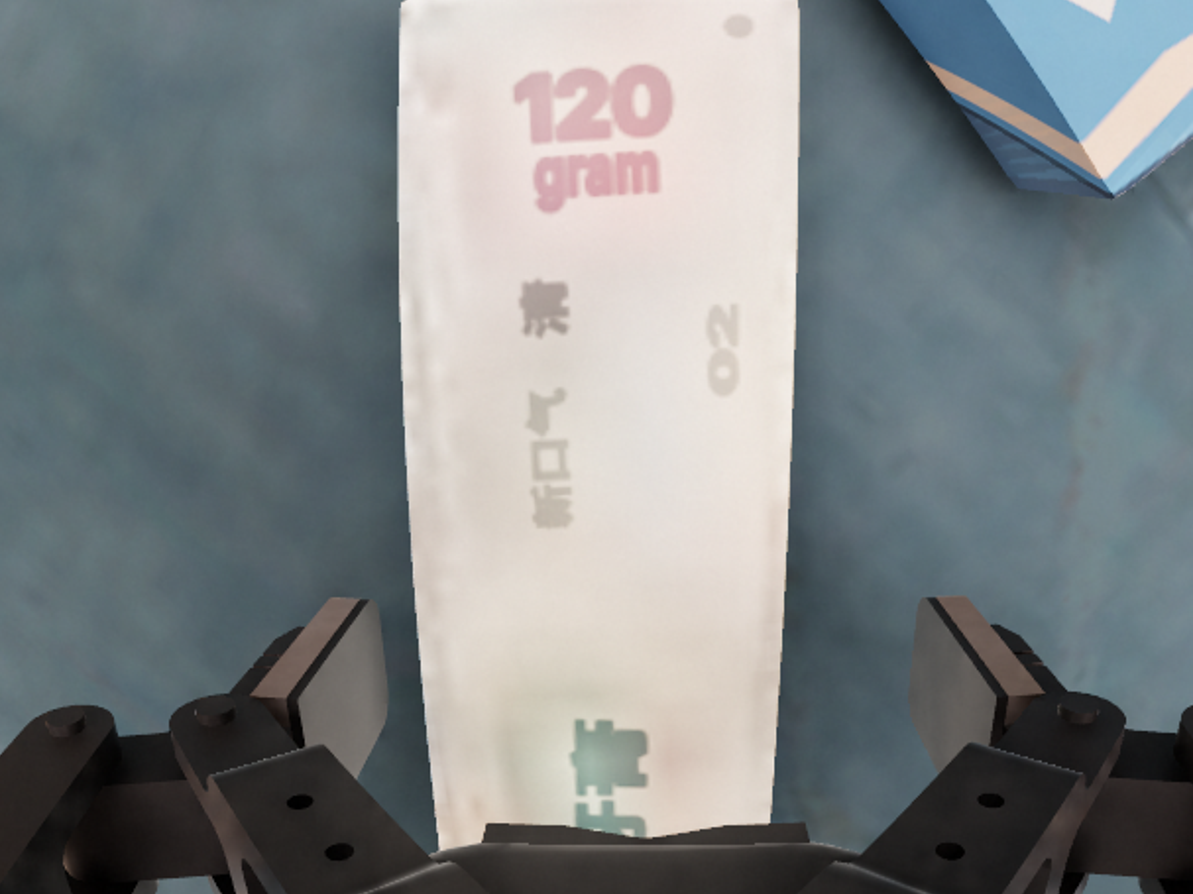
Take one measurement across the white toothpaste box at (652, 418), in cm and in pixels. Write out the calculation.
Actual span ~ 5.7 cm
Edges: (404, 418), (792, 418)
Span in the image = 792 - 404 = 388 px
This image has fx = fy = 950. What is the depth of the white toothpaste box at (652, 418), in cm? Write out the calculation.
Distance from the camera = focal length * actual span / span in the image = 950 * 5.7 / 388 = 14.0 cm
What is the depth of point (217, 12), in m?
0.161
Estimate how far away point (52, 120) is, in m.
0.165
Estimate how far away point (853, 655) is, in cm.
19.1
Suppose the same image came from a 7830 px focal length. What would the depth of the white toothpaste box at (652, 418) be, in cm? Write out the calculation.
Distance from the camera = focal length * actual span / span in the image = 7830 * 5.7 / 388 = 115.0 cm
